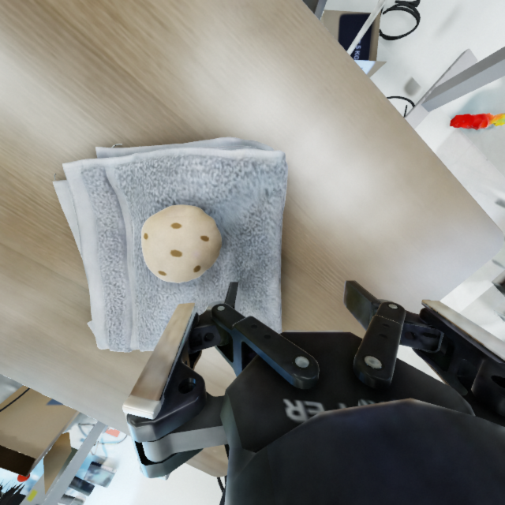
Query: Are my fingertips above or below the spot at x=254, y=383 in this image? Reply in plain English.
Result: In the image, the fingertips are above the spot at x=254, y=383.
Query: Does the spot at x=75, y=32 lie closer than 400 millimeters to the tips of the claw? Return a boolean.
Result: true
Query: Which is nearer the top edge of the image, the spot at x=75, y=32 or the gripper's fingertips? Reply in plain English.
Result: The spot at x=75, y=32 is closer to the top edge than the gripper's fingertips.
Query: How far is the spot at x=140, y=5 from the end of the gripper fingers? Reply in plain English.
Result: The spot at x=140, y=5 is located 225 millimeters from the end effector's fingertips.
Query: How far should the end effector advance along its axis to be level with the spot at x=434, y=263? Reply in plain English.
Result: To be level with the spot at x=434, y=263, the gripper must still advance 14 millimeters.
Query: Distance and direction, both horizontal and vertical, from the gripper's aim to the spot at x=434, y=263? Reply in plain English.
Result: For the TCP to aim directly at the spot at x=434, y=263, the required in-plane correction is 138 millimeters to the right and 15 millimeters up.
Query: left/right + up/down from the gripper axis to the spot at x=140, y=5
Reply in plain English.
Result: The sideways and vertical offset from the gripper's axis to the spot at x=140, y=5 is 108 millimeters to the left and 197 millimeters up.
